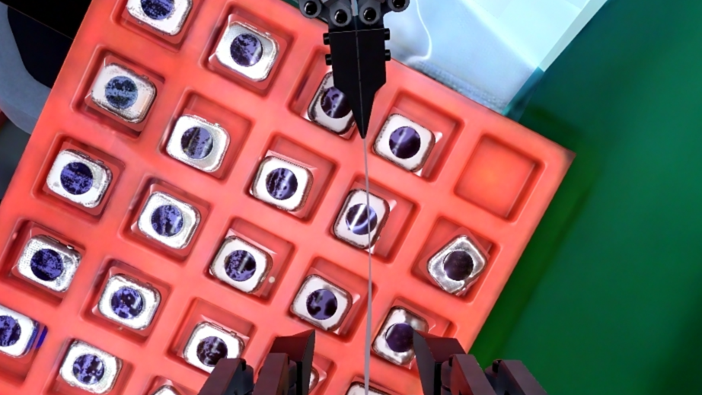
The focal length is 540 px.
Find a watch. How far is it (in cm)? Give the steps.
Pixel: (125, 289)
Edge pixels: (119, 325), (140, 277)
Span in pixels = √((140 - 119)² + (325 - 277)²) = 52 px
Actual span ≈ 4.4 cm
Depth = focal length · actual span / span in pixels = 540 · 4.4 / 52 = 45.7 cm
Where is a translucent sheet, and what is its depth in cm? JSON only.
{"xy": [555, 1], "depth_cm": 44.8}
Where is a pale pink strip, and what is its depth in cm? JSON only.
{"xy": [368, 338], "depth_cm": 29.8}
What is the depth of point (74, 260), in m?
0.43
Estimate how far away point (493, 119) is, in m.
0.43
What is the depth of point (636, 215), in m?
0.47
